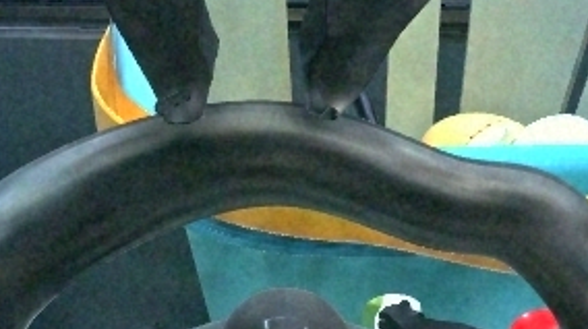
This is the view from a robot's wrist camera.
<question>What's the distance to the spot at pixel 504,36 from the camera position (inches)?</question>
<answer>16.8</answer>
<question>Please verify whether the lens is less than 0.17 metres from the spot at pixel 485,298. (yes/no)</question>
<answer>No</answer>
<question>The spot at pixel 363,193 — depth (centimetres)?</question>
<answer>14.1</answer>
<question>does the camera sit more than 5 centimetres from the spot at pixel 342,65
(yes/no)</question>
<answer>Yes</answer>
